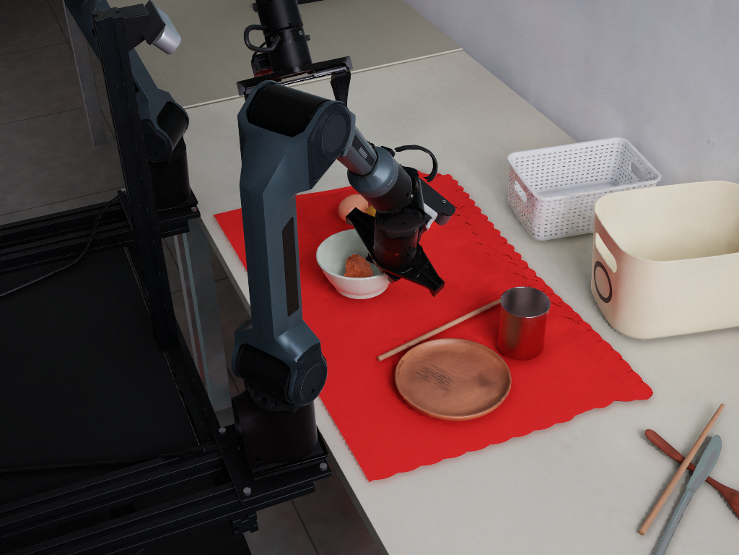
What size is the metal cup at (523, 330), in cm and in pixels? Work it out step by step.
Physical span ≈ 10.0 cm
Edge pixels: (522, 360), (526, 286)
Span in pixels = √((526 - 522)² + (360 - 286)²) = 74 px
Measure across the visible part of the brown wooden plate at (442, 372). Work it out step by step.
Physical span ≈ 15.3 cm
Edge pixels: (394, 379), (511, 379)
Span in pixels = 511 - 394 = 117 px
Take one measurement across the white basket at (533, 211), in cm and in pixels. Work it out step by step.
Physical span ≈ 24.4 cm
Edge pixels: (508, 199), (660, 176)
Span in pixels = √((660 - 508)² + (199 - 176)²) = 154 px
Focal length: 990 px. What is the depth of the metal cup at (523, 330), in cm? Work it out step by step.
Distance from the camera = focal length × physical span / span in pixels = 990 × 10.0 / 74 = 133.8 cm
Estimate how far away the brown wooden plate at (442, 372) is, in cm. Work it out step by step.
Distance from the camera = focal length × physical span / span in pixels = 990 × 15.3 / 117 = 129.5 cm
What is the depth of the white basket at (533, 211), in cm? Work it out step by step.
Distance from the camera = focal length × physical span / span in pixels = 990 × 24.4 / 154 = 156.9 cm
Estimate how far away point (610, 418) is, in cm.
126.1
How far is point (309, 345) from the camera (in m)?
1.062
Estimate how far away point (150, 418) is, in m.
1.287
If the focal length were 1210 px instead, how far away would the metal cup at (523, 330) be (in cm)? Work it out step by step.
Distance from the camera = focal length × physical span / span in pixels = 1210 × 10.0 / 74 = 163.5 cm
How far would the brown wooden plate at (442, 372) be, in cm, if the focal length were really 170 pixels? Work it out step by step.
Distance from the camera = focal length × physical span / span in pixels = 170 × 15.3 / 117 = 22.2 cm
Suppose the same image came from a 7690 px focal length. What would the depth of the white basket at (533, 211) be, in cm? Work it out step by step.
Distance from the camera = focal length × physical span / span in pixels = 7690 × 24.4 / 154 = 1218.4 cm
